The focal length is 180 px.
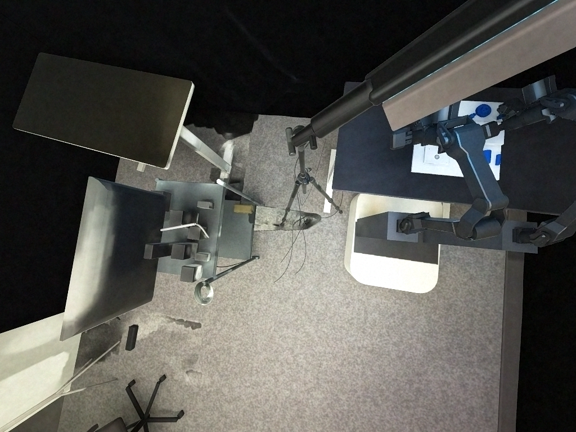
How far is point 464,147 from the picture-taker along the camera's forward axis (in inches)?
17.73

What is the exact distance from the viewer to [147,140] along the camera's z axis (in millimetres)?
1067

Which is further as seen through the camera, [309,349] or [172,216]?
[309,349]

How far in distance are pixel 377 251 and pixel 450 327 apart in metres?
1.024

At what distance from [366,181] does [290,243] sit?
105.6 centimetres

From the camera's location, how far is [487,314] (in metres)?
1.545

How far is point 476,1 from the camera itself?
0.210m

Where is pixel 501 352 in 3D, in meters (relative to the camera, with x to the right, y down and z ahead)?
(1.803, 1.157, 1.504)

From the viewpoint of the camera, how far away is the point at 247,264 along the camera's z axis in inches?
71.57

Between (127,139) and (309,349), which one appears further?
(309,349)

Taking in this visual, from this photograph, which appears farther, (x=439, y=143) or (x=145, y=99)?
(x=145, y=99)

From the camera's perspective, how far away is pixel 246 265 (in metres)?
1.819

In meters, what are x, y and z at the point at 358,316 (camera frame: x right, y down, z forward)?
(0.658, 0.936, 1.660)

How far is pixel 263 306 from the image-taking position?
69.45 inches

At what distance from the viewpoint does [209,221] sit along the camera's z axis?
998 mm

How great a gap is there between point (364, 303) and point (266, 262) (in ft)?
3.273

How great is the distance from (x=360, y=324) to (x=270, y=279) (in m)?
0.931
